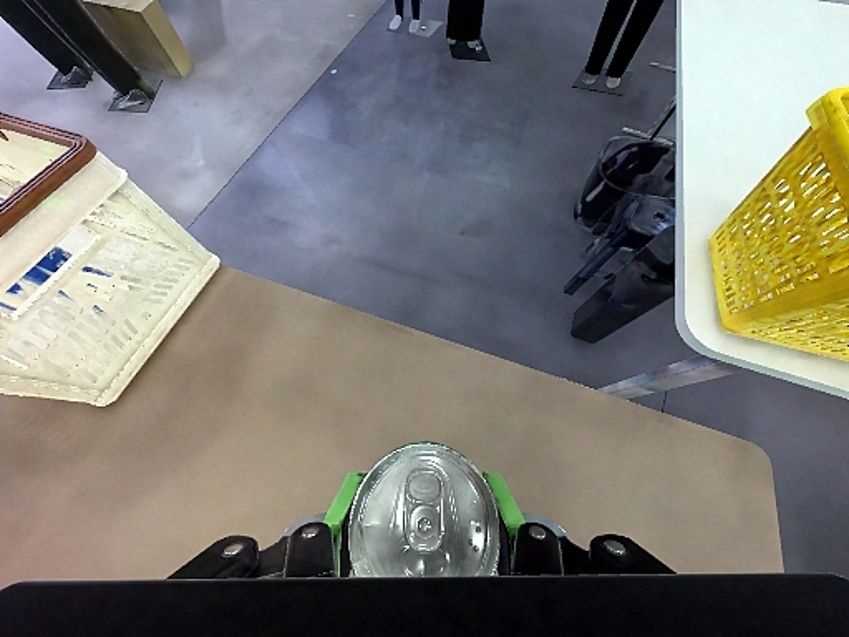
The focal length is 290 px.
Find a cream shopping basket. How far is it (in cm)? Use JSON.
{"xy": [82, 360], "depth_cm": 34.1}
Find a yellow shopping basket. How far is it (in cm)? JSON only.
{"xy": [834, 150], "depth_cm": 28.3}
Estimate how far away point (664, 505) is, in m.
0.335
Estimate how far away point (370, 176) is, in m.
1.790
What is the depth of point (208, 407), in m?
0.380
